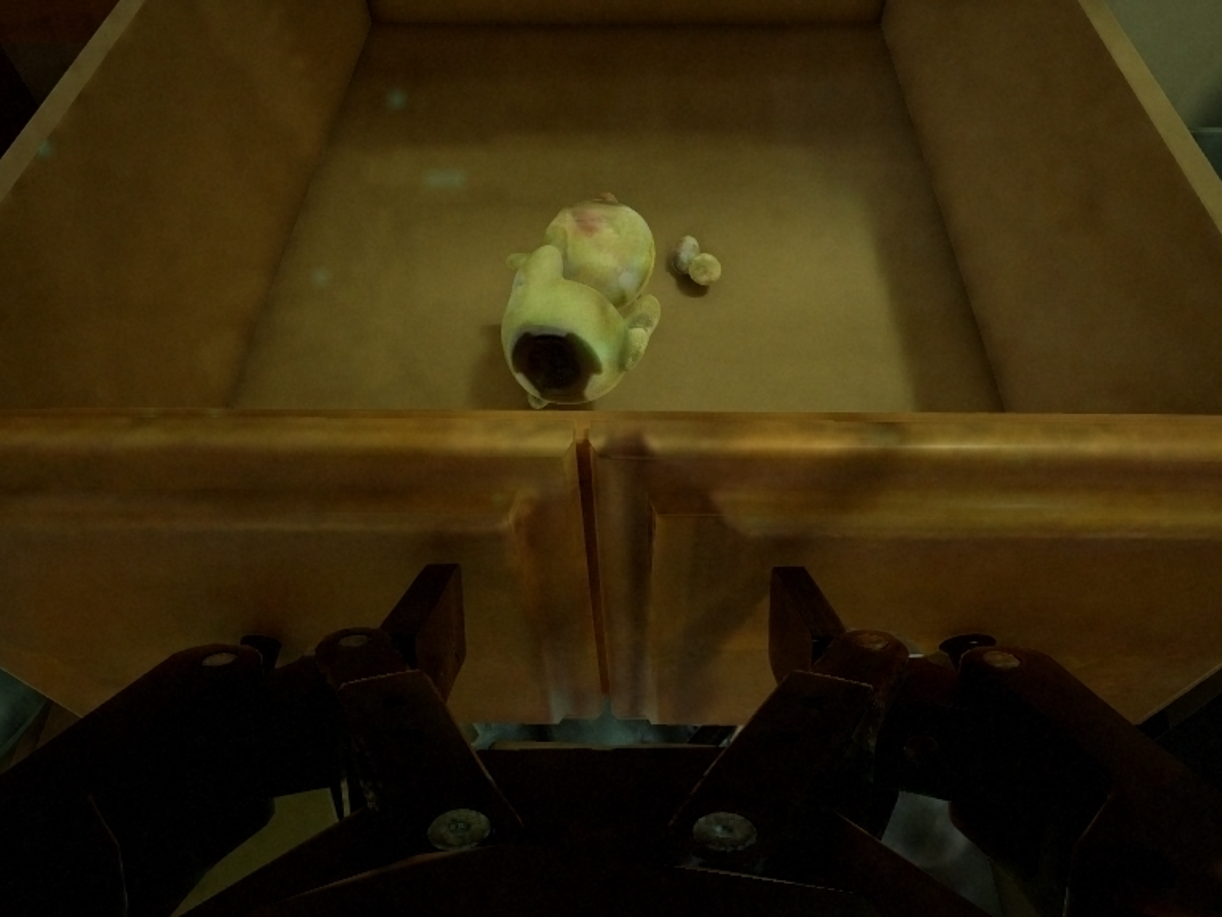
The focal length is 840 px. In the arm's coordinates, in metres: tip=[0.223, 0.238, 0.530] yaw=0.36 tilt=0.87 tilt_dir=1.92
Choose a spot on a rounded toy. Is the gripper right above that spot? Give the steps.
Rounded toy: at (579, 257)
Spot straight below the gripper: below the picture
Error right in the picture ≈ -0.015 m
Error up in the picture ≈ 0.144 m
Picture right, in the arm's axes = (cos(yaw), sin(yaw)) = (cos(0.36), sin(0.36)) = (0.936, 0.352)
Picture up, in the arm's axes = (-sin(yaw), cos(yaw)) = (-0.352, 0.936)
Move = error right × picture right + error up × picture up = -0.015 × (0.936, 0.352) + 0.144 × (-0.352, 0.936) = (-0.065, 0.130) m
Goal = tip + move = (0.223, 0.238) + (-0.065, 0.130) = (0.158, 0.368) m
Distance to move = √((-0.065)² + 0.130²) = 0.145 m
Lined up (within 0.02 m)? 0.145 ≥ 0.02, so no
